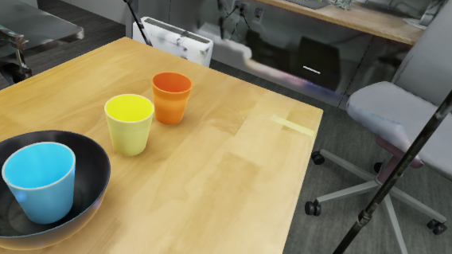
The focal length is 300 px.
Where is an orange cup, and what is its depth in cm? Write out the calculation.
Position in the image: (176, 97)
Opposite edges: (171, 71), (171, 124)
Apparent span = 124 − 71 = 53 px
Actual span ≈ 10.5 cm
Distance from the camera = focal length × actual span / apparent span = 300 × 10.5 / 53 = 59.4 cm
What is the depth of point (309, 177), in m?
1.612
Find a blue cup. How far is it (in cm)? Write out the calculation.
Position in the image: (52, 164)
Opposite edges: (26, 146), (68, 212)
Apparent span = √((68 − 26)² + (212 − 146)²) = 78 px
Actual span ≈ 10.1 cm
Distance from the camera = focal length × actual span / apparent span = 300 × 10.1 / 78 = 38.8 cm
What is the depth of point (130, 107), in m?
0.519
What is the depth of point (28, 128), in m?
0.522
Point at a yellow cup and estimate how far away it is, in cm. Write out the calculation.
Position in the image: (129, 133)
Opposite edges: (129, 94), (129, 156)
Apparent span = 156 − 94 = 62 px
Actual span ≈ 10.4 cm
Distance from the camera = focal length × actual span / apparent span = 300 × 10.4 / 62 = 50.3 cm
